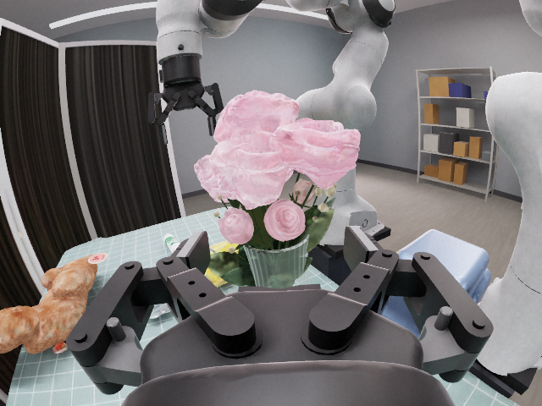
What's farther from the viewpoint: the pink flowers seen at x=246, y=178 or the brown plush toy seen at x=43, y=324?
the brown plush toy

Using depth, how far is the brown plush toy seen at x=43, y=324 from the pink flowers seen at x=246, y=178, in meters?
~0.477m

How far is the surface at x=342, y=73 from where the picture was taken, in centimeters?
~47.6cm

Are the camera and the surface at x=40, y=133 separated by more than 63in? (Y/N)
N

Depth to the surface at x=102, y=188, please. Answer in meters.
~1.203m

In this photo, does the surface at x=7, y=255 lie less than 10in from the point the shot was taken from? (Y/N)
N

